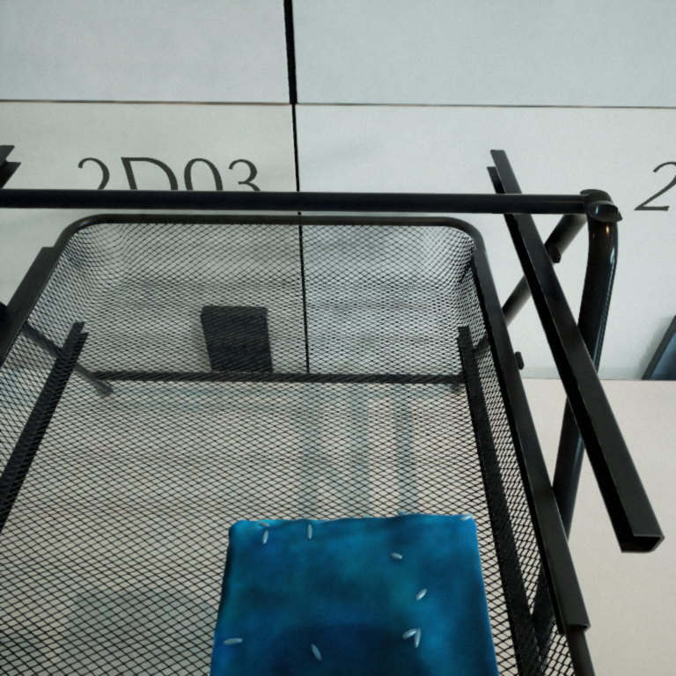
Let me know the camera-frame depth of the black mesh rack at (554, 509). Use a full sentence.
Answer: The distance from the camera to the black mesh rack at (554, 509) is 24.1 cm.
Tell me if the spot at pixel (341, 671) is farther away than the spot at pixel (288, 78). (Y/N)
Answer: N
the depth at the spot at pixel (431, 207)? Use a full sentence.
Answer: The spot at pixel (431, 207) is at a depth of 22.2 cm.
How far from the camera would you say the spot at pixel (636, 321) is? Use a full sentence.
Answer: From the lens, the spot at pixel (636, 321) is about 47.5 cm away.
